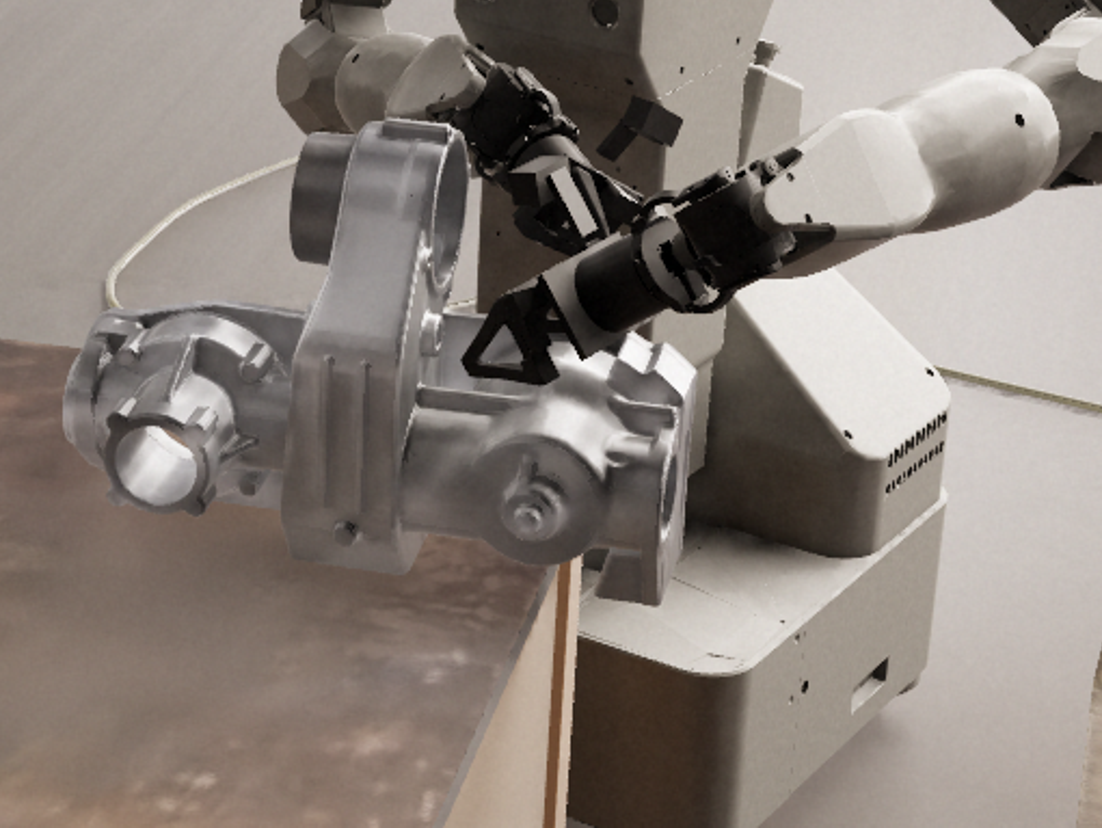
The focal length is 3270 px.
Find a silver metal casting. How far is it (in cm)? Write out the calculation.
Position in the image: (336, 394)
Endpoints: (360, 568), (416, 121)
Apparent size = √((416 - 360)² + (568 - 121)²) = 450 px
Real size ≈ 33.6 cm
Distance from the camera = focal length × real size / apparent size = 3270 × 33.6 / 450 = 244.2 cm
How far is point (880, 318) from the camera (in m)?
3.204
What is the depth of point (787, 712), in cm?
298.7
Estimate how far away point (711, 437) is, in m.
3.108
